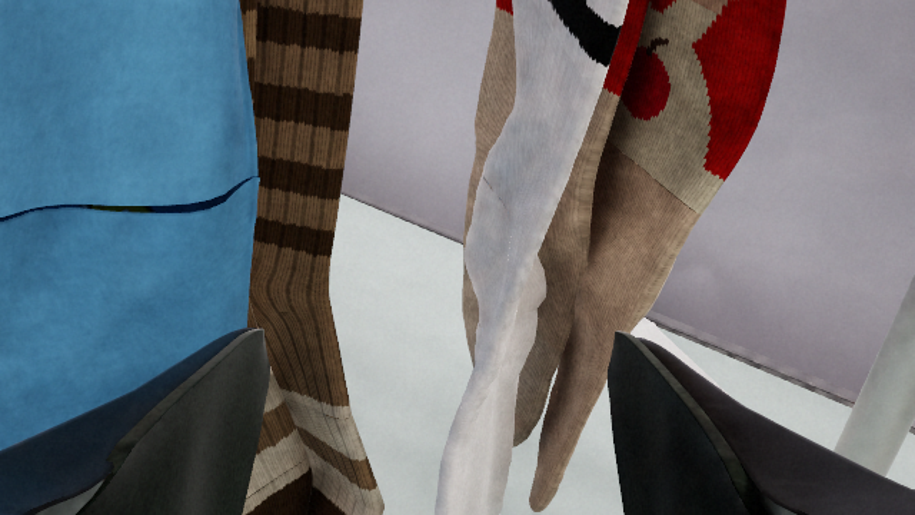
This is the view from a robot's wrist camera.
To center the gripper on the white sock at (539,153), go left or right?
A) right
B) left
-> A
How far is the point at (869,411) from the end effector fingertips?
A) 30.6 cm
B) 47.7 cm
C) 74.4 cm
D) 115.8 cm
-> A
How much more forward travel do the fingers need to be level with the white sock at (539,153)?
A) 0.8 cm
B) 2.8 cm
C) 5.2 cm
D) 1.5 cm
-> C
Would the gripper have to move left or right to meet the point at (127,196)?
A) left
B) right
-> A
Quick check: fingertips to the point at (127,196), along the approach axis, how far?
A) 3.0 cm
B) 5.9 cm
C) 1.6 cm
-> B
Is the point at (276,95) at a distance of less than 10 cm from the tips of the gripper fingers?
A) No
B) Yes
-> A
